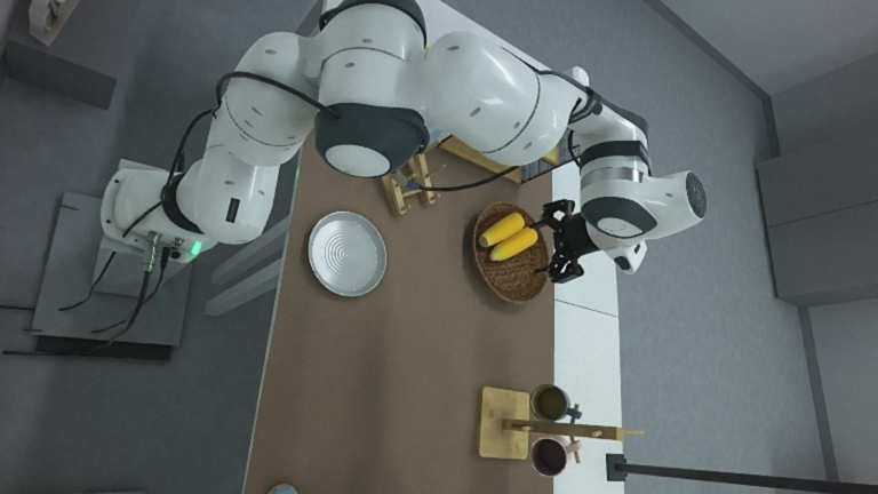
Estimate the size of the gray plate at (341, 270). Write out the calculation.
Physical span ≈ 18.5 cm
Opposite edges: (347, 211), (347, 296)
Apparent span = 296 − 211 = 85 px
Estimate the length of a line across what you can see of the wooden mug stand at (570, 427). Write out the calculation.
Physical span ≈ 37.5 cm
Opposite edges: (478, 421), (644, 432)
Apparent span = √((644 − 478)² + (432 − 421)²) = 166 px
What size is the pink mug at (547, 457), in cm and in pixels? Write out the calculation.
Physical span ≈ 9.8 cm
Opposite edges: (536, 472), (563, 438)
Apparent span = √((563 − 536)² + (472 − 438)²) = 43 px
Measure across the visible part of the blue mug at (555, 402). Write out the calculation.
Physical span ≈ 7.6 cm
Opposite edges: (555, 386), (555, 420)
Apparent span = 420 − 386 = 34 px
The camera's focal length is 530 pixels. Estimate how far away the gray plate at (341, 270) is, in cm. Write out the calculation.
Depth = focal length × physical span ÷ apparent span = 530 × 18.5 ÷ 85 = 115.4 cm
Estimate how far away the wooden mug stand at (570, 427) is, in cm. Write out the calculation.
Depth = focal length × physical span ÷ apparent span = 530 × 37.5 ÷ 166 = 119.7 cm
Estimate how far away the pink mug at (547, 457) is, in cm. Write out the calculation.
Depth = focal length × physical span ÷ apparent span = 530 × 9.8 ÷ 43 = 120.8 cm
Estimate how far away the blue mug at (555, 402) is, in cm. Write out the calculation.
Depth = focal length × physical span ÷ apparent span = 530 × 7.6 ÷ 34 = 118.5 cm
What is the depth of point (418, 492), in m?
1.150
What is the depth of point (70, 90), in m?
1.550
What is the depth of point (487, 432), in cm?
127.9
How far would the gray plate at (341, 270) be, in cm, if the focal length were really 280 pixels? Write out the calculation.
Depth = focal length × physical span ÷ apparent span = 280 × 18.5 ÷ 85 = 60.9 cm
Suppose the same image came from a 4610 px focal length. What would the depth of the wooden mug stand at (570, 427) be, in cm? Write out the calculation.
Depth = focal length × physical span ÷ apparent span = 4610 × 37.5 ÷ 166 = 1041.4 cm
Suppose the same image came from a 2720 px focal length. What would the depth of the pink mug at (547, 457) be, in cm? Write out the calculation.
Depth = focal length × physical span ÷ apparent span = 2720 × 9.8 ÷ 43 = 619.9 cm
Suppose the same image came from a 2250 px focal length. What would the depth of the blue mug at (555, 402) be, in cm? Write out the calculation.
Depth = focal length × physical span ÷ apparent span = 2250 × 7.6 ÷ 34 = 502.9 cm
